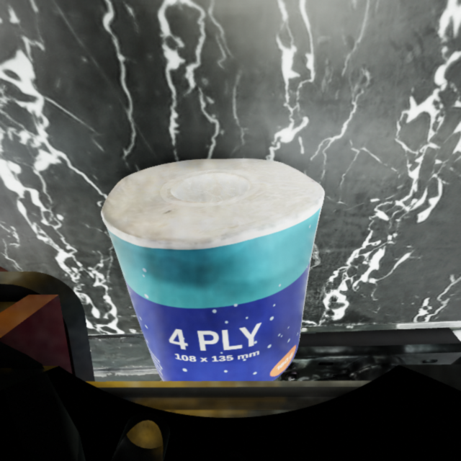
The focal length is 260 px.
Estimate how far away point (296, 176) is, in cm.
14.7
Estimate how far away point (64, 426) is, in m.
0.014
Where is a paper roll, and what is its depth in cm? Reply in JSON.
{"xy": [228, 274], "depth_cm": 10.6}
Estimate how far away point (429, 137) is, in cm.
17.5
